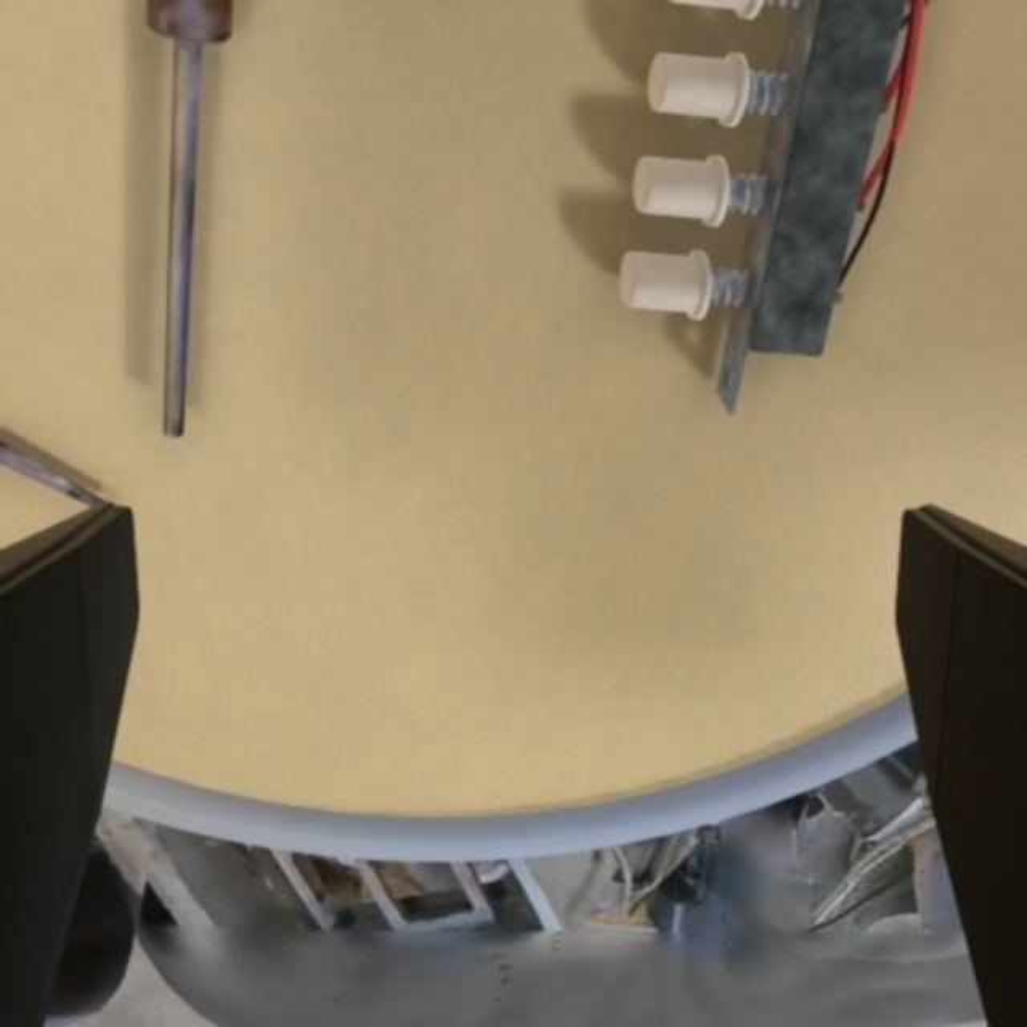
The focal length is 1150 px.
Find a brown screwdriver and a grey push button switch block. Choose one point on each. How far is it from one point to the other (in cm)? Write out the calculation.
Brown screwdriver: pixel (206, 28), depth ≈ 19.1 cm
Grey push button switch block: pixel (798, 209), depth ≈ 21.0 cm
Gap across the image ≈ 10.6 cm
Depth gap = 21.0 - 19.1 = 1.9 cm
Distance = √(gap across the image² + depth gap²) = √(10.6² + 1.9²) = 10.8 cm
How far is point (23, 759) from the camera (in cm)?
8.6
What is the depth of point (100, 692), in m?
0.100
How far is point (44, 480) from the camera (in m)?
0.239
